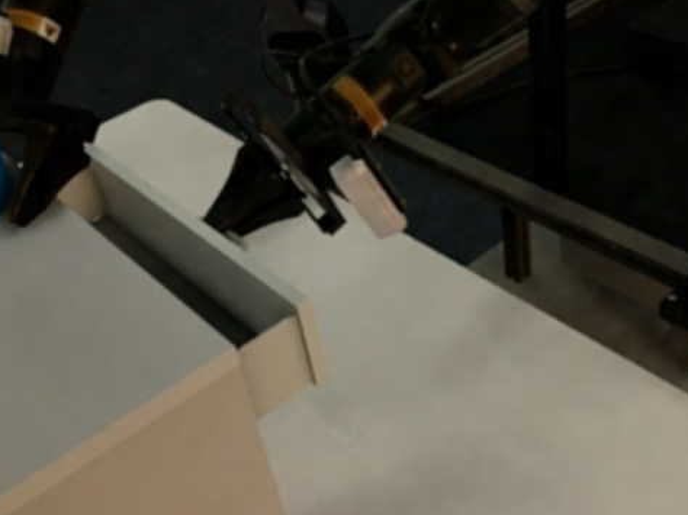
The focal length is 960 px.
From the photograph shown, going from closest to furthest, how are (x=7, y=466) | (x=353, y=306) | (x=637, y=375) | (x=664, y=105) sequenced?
(x=7, y=466) → (x=637, y=375) → (x=353, y=306) → (x=664, y=105)

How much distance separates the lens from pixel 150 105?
1591 millimetres

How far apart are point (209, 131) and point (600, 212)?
64.3 cm

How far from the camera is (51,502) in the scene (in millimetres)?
533

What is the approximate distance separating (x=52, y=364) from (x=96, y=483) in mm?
81

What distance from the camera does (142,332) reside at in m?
0.594

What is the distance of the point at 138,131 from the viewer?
1.527 metres

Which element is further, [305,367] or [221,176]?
[221,176]

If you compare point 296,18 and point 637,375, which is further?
point 296,18

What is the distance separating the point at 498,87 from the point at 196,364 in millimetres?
944

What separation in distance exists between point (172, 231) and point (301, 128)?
12.8 centimetres

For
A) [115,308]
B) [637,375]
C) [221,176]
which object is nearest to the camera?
[115,308]

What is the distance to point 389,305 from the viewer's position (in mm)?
1107

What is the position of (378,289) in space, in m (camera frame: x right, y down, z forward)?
(0.040, 0.038, 1.132)

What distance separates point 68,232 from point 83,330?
0.375 ft

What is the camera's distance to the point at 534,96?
109.8cm

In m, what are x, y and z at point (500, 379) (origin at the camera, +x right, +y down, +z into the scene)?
(0.162, 0.126, 0.988)

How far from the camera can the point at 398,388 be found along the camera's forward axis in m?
1.002

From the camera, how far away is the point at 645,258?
3.348 ft

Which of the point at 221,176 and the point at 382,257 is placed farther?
the point at 221,176

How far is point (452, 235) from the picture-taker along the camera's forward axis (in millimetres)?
2426

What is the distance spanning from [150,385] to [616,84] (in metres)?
0.994

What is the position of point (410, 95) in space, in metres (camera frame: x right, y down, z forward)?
(0.053, -0.130, 0.770)
